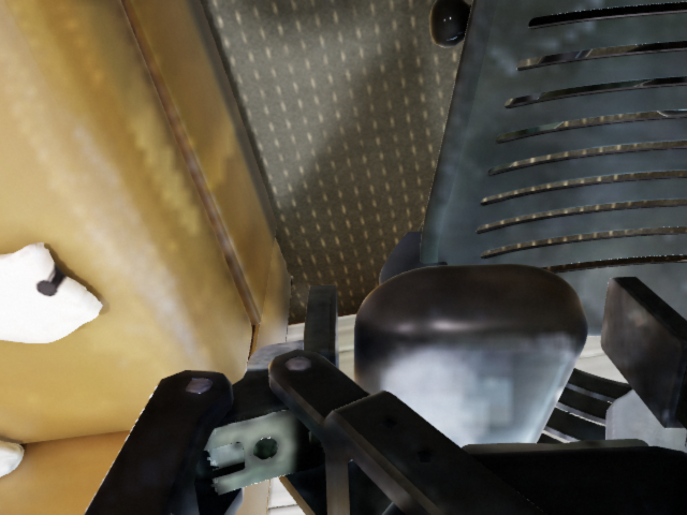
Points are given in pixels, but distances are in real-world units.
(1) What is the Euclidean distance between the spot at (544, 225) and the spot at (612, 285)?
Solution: roughly 32.9 cm
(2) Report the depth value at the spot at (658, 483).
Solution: roughly 8.7 cm
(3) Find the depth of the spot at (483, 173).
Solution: roughly 42.2 cm
